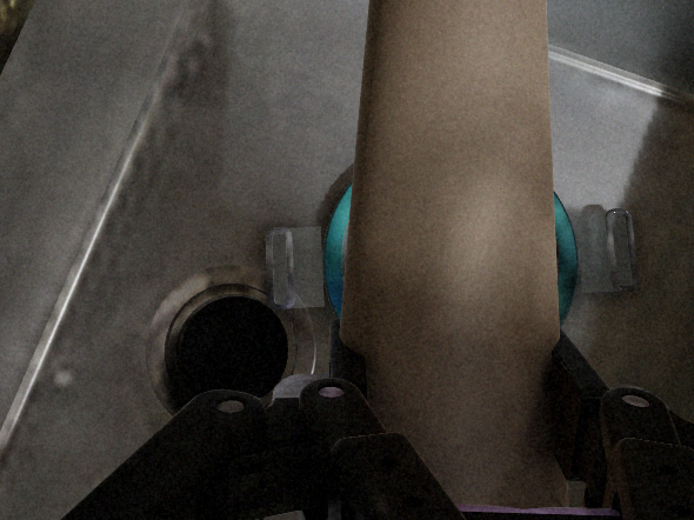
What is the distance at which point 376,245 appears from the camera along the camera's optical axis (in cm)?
14.6

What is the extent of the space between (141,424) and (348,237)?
0.29m

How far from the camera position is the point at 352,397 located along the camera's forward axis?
0.390ft

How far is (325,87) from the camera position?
0.42 metres

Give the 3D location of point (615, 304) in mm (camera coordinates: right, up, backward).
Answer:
(163, -27, -394)

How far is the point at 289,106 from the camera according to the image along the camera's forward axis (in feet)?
1.37

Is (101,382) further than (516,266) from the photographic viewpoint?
Yes

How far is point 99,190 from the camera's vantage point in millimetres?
398

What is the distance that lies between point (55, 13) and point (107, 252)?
0.504 feet

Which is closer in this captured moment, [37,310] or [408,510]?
[408,510]

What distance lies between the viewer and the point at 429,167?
14.5 centimetres

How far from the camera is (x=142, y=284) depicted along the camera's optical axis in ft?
1.33

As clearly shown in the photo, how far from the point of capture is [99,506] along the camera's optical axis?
0.290 feet

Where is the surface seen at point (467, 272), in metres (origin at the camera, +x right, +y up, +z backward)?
(0.026, -0.003, -0.143)

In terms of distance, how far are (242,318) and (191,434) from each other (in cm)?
31.7

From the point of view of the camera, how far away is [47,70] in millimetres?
308

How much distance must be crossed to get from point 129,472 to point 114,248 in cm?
33.4

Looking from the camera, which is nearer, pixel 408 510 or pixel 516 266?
pixel 408 510

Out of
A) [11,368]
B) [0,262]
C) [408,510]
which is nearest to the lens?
[408,510]

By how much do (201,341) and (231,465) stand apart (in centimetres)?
31.6

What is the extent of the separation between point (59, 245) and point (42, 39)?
0.12 meters

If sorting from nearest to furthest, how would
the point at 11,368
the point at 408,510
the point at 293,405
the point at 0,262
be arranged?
the point at 408,510, the point at 293,405, the point at 0,262, the point at 11,368

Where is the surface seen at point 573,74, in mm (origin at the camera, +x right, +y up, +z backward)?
(144, 118, -414)
